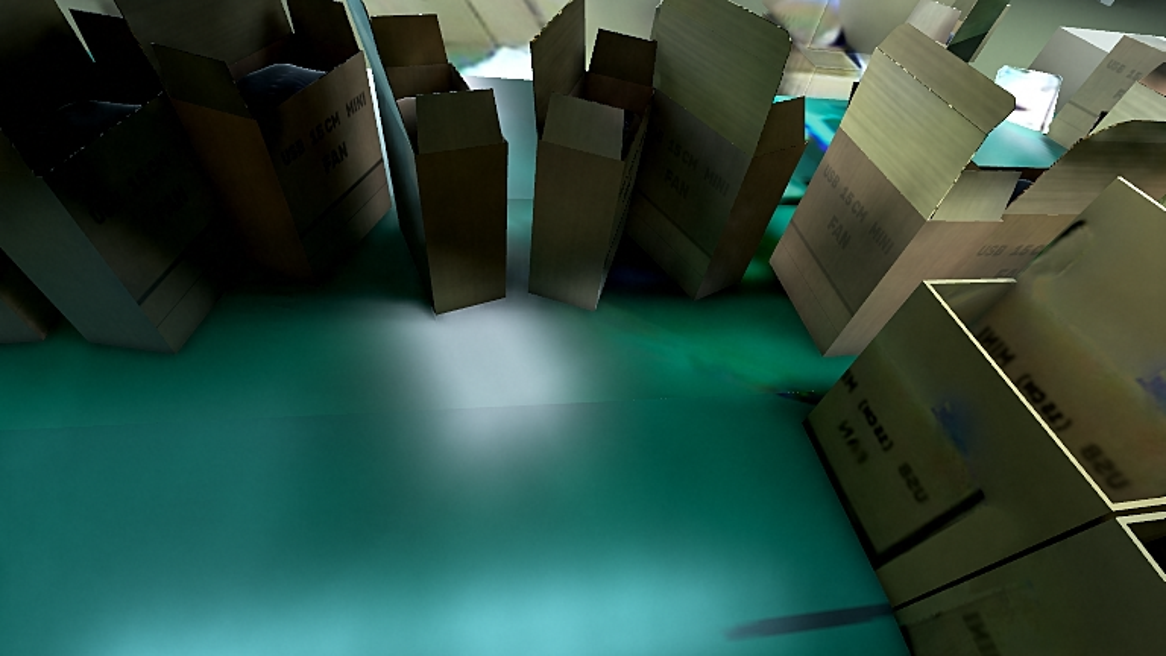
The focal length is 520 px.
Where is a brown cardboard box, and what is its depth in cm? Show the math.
Pixel: (869, 199)
Opposite edges: (810, 336), (979, 72)
Span in pixels = √((979 − 810)² + (336 − 72)²) = 313 px
Physical span ≈ 34.7 cm
Depth = focal length × physical span / span in pixels = 520 × 34.7 / 313 = 57.6 cm
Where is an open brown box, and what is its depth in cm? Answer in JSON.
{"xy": [430, 135], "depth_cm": 49.5}
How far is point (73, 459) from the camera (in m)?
0.50
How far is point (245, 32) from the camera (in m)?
0.58
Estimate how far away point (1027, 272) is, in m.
0.46
